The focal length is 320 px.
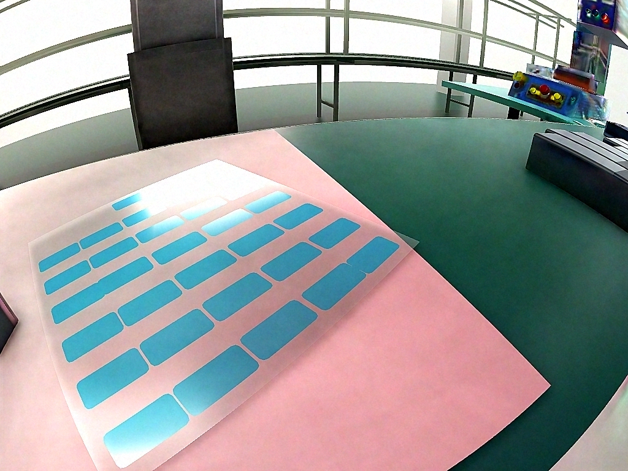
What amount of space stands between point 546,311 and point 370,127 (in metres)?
0.323

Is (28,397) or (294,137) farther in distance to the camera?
(294,137)

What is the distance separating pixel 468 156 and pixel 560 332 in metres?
0.245

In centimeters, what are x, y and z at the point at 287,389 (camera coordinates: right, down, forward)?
(-0.9, 5.5, 10.6)

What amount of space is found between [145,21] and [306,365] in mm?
422

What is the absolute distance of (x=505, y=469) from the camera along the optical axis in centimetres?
7.4

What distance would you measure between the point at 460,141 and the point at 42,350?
0.444m

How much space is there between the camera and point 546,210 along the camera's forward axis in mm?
222

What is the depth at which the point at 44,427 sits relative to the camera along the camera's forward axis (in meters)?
0.077

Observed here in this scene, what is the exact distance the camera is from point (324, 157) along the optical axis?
0.302 meters

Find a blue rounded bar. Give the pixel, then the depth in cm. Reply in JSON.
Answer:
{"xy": [121, 203], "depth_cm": 21.6}

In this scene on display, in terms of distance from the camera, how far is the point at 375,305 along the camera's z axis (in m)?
0.141

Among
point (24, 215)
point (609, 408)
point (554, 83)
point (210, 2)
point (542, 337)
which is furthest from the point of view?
point (554, 83)

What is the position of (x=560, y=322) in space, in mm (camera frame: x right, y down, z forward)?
(125, 44, 126)

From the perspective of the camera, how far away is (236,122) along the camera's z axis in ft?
1.383

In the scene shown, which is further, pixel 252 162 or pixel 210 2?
pixel 210 2

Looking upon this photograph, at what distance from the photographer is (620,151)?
0.278m

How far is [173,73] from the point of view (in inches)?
13.62
